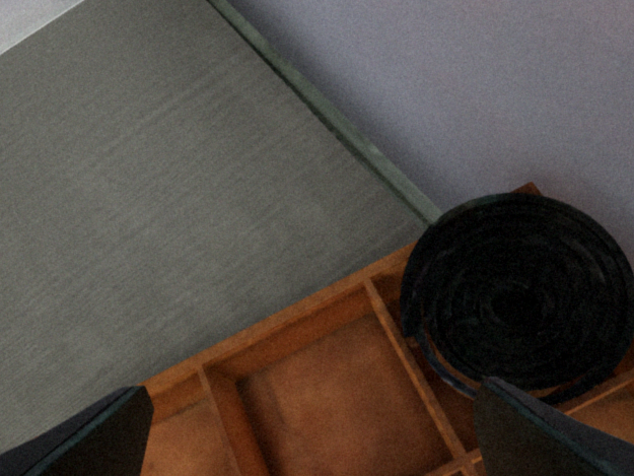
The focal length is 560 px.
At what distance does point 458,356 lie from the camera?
227 millimetres

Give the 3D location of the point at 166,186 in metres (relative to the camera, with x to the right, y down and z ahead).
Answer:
(-0.096, -0.033, 0.359)

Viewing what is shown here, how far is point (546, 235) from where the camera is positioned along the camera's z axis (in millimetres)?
215

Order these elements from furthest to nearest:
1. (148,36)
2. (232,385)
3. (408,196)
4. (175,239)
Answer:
(148,36) > (408,196) > (175,239) > (232,385)

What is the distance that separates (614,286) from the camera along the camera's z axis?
0.666 feet

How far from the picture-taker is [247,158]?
0.355m

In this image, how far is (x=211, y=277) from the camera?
32.5 cm

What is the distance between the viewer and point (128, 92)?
15.73 inches

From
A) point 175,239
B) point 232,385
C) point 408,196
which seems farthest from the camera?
point 408,196

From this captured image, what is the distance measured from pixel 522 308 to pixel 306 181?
6.11 inches

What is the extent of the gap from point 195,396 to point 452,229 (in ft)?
0.510

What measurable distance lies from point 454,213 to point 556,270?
0.043 metres

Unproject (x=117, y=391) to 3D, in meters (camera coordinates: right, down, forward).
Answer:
(-0.049, 0.037, 0.137)

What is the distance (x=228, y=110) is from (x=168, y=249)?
103mm

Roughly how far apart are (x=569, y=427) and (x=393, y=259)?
0.508ft

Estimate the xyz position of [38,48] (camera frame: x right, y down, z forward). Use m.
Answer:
(-0.218, -0.148, 0.439)

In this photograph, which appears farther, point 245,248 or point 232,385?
point 245,248

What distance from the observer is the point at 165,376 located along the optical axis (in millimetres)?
254

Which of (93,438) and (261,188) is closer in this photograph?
(93,438)

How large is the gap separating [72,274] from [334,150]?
177 mm

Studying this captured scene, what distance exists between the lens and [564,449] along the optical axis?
0.093 meters

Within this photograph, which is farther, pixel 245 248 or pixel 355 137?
pixel 355 137

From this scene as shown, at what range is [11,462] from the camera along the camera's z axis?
0.094 meters
